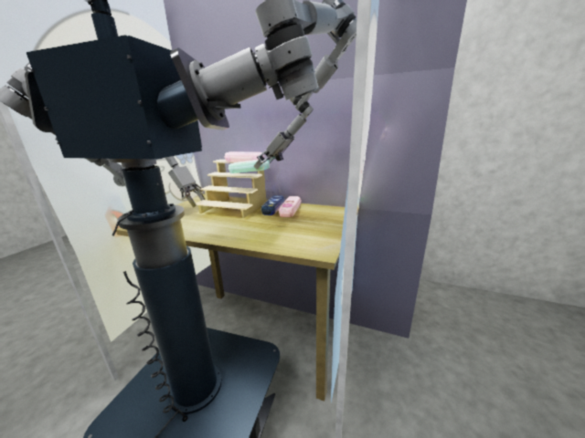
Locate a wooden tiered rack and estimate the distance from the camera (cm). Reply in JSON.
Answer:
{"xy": [219, 197], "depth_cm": 137.1}

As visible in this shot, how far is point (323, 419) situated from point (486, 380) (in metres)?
0.801

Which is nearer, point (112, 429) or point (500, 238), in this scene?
point (112, 429)

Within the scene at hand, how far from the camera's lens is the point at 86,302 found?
3.473 feet

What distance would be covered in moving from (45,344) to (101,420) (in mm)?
1006

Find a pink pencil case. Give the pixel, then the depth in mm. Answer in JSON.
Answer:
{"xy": [293, 203], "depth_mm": 1216}

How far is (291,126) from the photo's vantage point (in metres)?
0.986

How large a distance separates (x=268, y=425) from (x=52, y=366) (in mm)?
1206

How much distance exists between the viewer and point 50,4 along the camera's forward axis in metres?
0.884

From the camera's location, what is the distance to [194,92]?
1.519 ft

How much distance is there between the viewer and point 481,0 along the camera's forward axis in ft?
4.189

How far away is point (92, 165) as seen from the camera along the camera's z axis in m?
1.032

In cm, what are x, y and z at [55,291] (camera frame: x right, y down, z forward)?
(-183.9, 56.3, 191.1)

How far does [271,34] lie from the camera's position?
468mm

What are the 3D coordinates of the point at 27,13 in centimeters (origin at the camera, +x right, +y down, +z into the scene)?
(-89.3, -69.6, 83.2)

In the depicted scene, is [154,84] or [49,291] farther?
[49,291]

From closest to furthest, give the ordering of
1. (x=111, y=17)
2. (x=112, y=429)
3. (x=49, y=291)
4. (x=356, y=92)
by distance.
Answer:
(x=356, y=92) → (x=111, y=17) → (x=112, y=429) → (x=49, y=291)

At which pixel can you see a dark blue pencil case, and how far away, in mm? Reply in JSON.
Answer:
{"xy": [272, 203], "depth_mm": 1213}

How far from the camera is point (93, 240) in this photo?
1.026 m

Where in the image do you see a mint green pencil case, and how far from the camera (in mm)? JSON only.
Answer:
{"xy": [245, 165], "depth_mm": 1136}

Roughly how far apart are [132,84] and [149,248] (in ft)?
1.256
